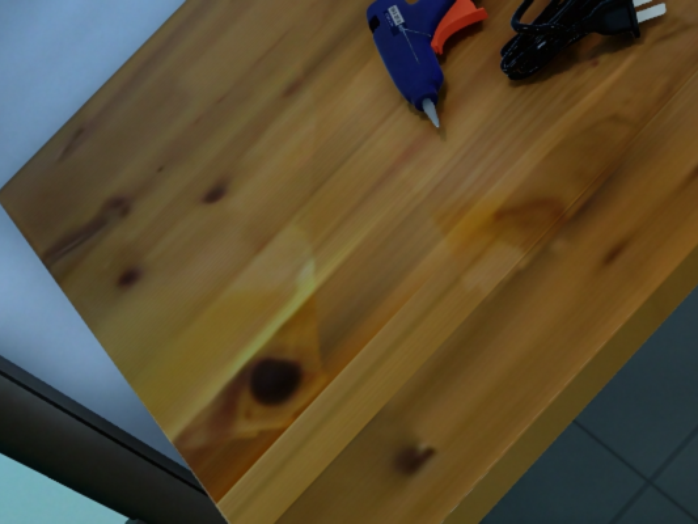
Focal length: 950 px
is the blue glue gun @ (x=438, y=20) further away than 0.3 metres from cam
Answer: Yes.
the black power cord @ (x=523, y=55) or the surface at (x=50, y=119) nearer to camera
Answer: The black power cord @ (x=523, y=55).
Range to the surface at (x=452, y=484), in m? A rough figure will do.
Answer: ~0.45 metres.
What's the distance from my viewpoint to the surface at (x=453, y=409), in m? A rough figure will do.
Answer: ~0.47 metres.
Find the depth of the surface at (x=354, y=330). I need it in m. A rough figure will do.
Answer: ~0.53 metres.
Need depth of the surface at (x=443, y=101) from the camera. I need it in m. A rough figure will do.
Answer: ~0.59 metres.
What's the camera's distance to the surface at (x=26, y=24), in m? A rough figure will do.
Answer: ~0.73 metres.
